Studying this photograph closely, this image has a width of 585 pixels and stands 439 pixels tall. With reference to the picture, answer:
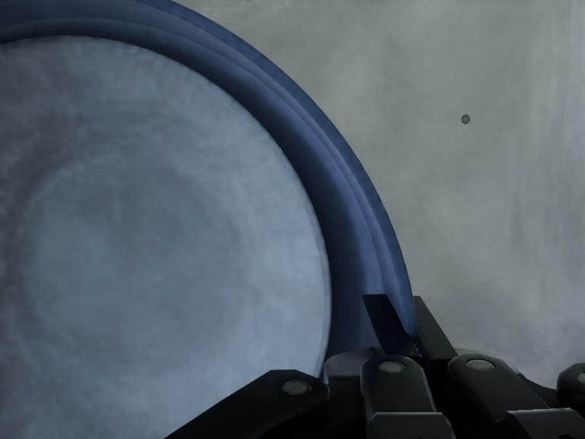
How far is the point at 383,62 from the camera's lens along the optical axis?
28.3 centimetres

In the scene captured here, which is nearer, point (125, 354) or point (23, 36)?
point (23, 36)

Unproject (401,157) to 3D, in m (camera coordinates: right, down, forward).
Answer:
(0.048, -0.027, 0.291)

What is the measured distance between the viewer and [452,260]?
29.9 centimetres

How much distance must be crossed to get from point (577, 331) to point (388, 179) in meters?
0.105

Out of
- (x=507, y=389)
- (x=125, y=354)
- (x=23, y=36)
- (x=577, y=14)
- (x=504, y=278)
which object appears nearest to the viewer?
(x=507, y=389)

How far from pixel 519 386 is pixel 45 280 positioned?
0.156m

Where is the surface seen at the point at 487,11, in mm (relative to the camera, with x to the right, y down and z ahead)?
(81, -86, 273)

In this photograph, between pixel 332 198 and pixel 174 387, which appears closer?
pixel 332 198

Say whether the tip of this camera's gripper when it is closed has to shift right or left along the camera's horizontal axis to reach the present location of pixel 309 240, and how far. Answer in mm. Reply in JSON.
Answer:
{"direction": "left", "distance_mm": 20}

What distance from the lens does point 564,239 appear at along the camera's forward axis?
0.284m

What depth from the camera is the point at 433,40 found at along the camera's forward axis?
27.8 cm

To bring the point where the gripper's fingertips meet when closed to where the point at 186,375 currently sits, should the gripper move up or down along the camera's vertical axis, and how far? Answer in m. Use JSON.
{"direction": "down", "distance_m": 0.021}

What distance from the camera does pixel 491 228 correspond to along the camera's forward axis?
293mm

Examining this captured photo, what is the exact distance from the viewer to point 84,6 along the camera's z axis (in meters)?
0.152

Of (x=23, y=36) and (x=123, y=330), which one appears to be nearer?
(x=23, y=36)

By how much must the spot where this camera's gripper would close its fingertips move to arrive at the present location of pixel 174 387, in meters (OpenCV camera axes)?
(-0.062, 0.025, 0.045)

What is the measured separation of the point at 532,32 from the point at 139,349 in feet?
0.653

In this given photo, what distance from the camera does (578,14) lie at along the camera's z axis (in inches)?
10.38

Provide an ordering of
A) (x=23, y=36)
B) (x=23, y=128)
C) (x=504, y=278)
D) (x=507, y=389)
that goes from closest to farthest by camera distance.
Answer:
(x=507, y=389) → (x=23, y=36) → (x=23, y=128) → (x=504, y=278)

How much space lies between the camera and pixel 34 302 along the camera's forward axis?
21.6 centimetres

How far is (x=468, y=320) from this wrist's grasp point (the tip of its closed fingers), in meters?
0.147

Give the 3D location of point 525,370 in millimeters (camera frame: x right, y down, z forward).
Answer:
(104, 68, 295)

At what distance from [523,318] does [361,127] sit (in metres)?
0.113

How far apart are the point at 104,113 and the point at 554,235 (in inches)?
7.72

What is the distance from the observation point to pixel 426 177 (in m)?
0.292

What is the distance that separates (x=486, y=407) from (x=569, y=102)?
0.657 feet
